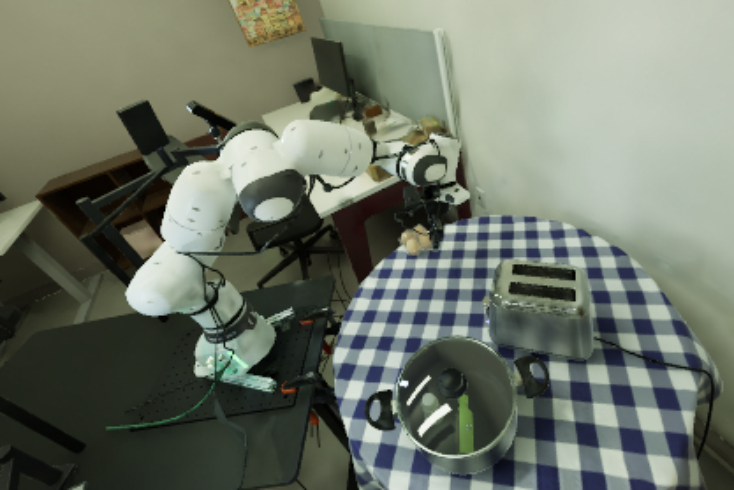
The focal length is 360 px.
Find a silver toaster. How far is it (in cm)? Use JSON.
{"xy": [548, 316], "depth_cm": 76.1}
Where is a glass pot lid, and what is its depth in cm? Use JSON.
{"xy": [472, 393], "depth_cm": 69.8}
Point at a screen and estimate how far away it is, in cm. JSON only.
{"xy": [335, 76], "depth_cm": 244.1}
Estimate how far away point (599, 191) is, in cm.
116.6
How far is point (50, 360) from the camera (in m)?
1.211
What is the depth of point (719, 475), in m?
1.176
